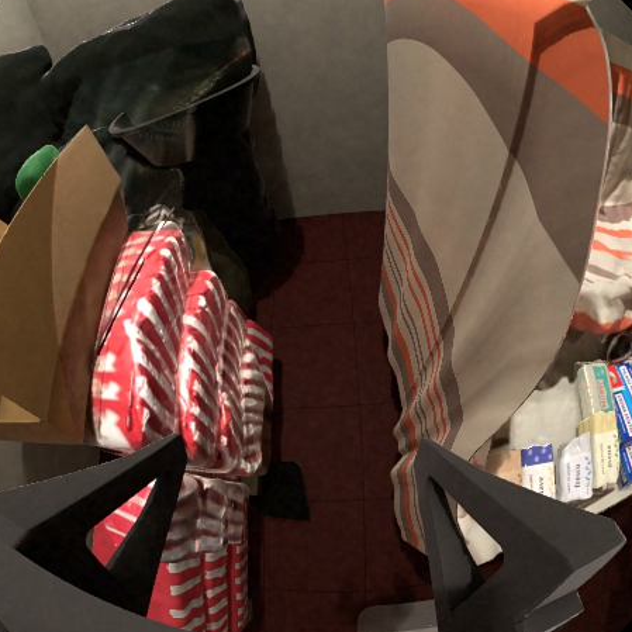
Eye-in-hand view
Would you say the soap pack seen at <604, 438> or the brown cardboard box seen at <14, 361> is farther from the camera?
the soap pack

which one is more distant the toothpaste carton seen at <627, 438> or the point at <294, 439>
the point at <294, 439>

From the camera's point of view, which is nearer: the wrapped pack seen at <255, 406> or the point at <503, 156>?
the point at <503, 156>

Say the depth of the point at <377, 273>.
approximately 119.0 centimeters

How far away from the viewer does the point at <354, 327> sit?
approximately 108.2 centimeters

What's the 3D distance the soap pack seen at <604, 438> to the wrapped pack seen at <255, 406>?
approximately 71.9 centimeters

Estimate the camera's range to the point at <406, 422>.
approximately 53.3 centimeters

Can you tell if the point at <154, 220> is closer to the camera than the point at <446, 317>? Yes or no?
no

